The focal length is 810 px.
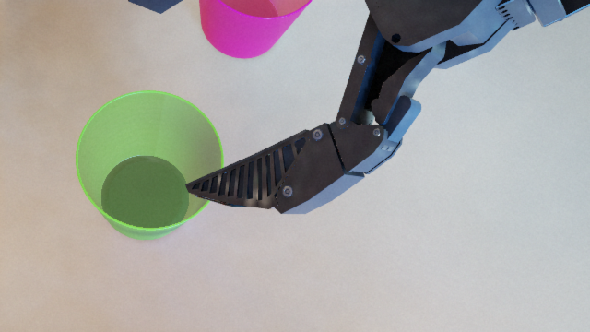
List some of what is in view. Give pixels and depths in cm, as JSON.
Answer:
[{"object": "green plastic cup", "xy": [125, 145], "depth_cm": 48.5}]

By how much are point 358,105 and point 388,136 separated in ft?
0.06

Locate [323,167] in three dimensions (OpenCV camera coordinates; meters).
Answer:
(0.012, 0.001, 0.342)

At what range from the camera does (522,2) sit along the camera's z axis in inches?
12.63

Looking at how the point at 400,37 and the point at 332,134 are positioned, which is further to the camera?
the point at 332,134

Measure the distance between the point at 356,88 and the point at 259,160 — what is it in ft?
0.18

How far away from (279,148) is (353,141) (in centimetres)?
3.4

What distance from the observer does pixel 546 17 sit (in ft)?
1.19

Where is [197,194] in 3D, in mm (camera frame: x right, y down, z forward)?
(-44, 13, 367)

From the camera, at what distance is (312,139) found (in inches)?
13.56

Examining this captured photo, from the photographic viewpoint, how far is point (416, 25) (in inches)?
12.28

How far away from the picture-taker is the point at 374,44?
33.5 centimetres

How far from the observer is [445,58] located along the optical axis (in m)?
0.35

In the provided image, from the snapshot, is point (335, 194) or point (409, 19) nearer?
point (409, 19)

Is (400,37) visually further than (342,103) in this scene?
No

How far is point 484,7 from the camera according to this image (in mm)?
308

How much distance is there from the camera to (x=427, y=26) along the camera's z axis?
1.017 feet

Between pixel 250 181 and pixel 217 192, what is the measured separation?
0.055 ft
